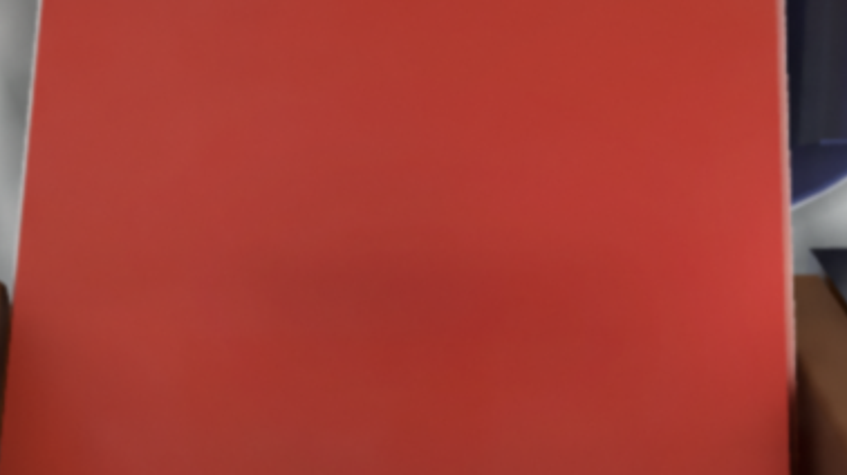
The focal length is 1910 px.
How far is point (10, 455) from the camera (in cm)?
7.5
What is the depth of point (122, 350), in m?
0.075
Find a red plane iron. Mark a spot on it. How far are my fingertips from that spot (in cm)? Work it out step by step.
Where the fingertips would meet: at (375, 436), depth ≈ 8.3 cm
Red plane iron: at (424, 267), depth ≈ 7.4 cm
Forward = object depth − fingertip depth = 7.4 − 8.3 = -0.9 cm
Right of the fingertips ≈ 0.2 cm
Down from the fingertips ≈ -0.7 cm
Distance = √(forward² + right² + down²) = √((-0.9)² + 0.2² + (-0.7)²) = 1.2 cm
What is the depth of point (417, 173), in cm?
7.5
